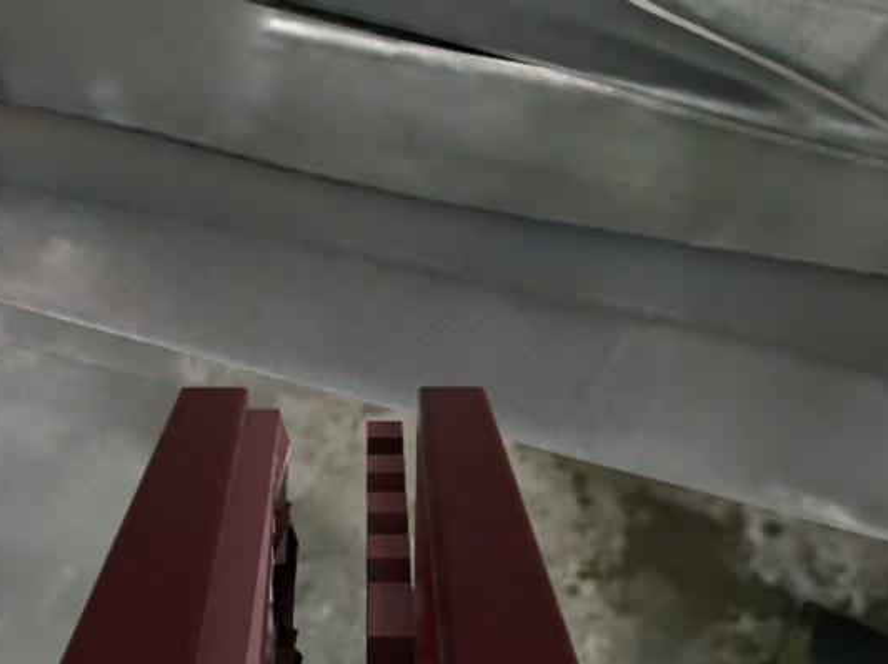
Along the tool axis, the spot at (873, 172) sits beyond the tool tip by 327 millimeters.
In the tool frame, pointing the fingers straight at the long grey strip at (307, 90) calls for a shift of 16 millimeters left and 46 millimeters down.
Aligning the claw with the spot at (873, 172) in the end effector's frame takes 164 millimeters right and 69 millimeters down.
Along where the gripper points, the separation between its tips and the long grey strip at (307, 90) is 344 millimeters.
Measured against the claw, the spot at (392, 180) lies right.
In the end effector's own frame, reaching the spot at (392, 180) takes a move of 11 millimeters right, 72 millimeters down and 330 millimeters forward.
